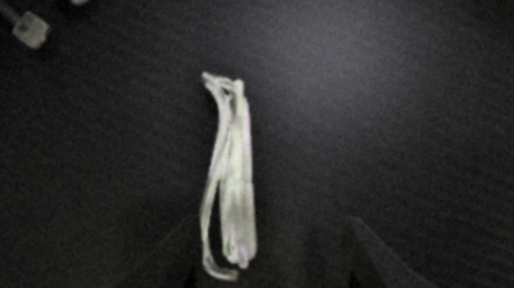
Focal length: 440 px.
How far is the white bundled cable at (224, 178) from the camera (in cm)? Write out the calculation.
Actual size ≈ 7.2 cm
Edge pixels: (219, 75), (230, 281)
Apparent size = √((230 - 219)² + (281 - 75)²) = 206 px
Distance = focal length · actual size / apparent size = 440 · 7.2 / 206 = 15.4 cm
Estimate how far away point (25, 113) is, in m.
0.17
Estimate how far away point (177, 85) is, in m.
0.17
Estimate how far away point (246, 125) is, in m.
0.15
